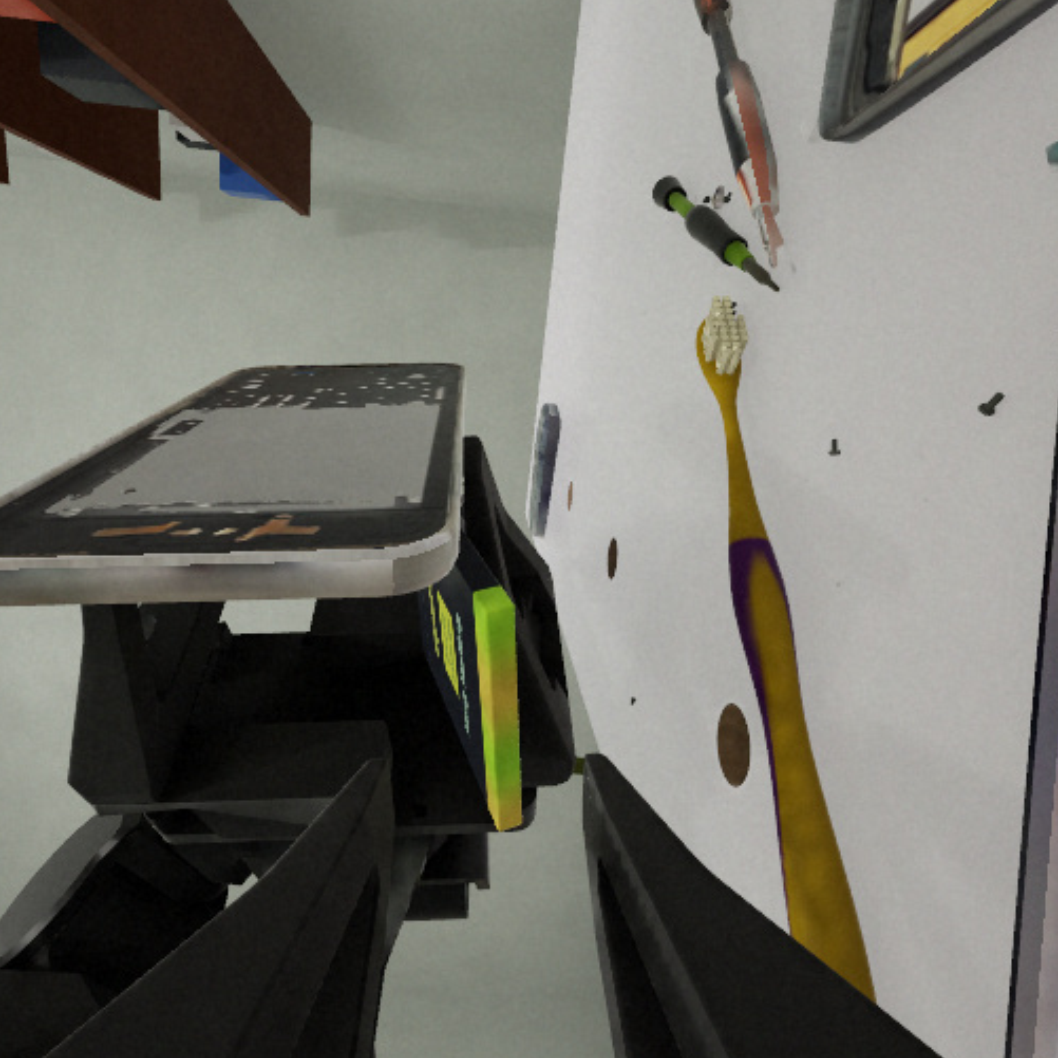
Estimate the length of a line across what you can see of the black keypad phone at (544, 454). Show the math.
True span ≈ 12.5 cm
Edge pixels: (533, 535), (552, 403)
Apparent span = √((552 - 533)² + (535 - 403)²) = 133 px
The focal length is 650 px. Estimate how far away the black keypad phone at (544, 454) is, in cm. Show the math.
Distance from the camera = focal length × true span / apparent span = 650 × 12.5 / 133 = 61.1 cm
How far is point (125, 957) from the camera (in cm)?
42.9
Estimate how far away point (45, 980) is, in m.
0.39
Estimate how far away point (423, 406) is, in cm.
15.6
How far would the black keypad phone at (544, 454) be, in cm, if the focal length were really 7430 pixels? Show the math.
Distance from the camera = focal length × true span / apparent span = 7430 × 12.5 / 133 = 698.3 cm
